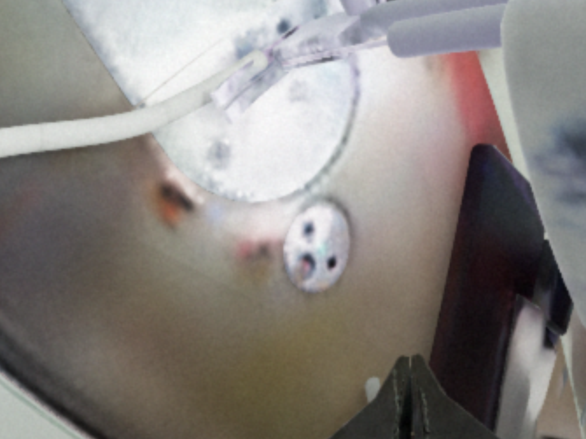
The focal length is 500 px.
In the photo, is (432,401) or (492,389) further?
(492,389)

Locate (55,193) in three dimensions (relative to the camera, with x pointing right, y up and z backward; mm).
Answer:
(-46, 6, -90)

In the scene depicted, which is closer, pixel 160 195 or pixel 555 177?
pixel 555 177

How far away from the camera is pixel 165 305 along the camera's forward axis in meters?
0.11

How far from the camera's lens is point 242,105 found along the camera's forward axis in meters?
0.11

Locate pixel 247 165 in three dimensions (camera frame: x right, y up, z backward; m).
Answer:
(-0.011, 0.013, -0.118)

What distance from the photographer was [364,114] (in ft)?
0.46

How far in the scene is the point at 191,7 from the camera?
0.339ft

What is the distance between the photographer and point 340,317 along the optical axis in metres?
0.14

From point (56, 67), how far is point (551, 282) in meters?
0.23

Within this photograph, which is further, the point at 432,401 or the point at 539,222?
the point at 539,222

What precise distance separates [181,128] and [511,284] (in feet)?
0.51

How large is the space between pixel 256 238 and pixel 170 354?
0.112 feet

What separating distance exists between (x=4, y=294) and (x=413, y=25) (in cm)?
8.7

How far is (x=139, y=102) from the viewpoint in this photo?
99mm

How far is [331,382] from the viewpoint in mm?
142

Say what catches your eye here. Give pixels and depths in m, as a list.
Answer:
- white cord (63,139): 0.087 m

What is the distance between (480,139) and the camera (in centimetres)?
18.4
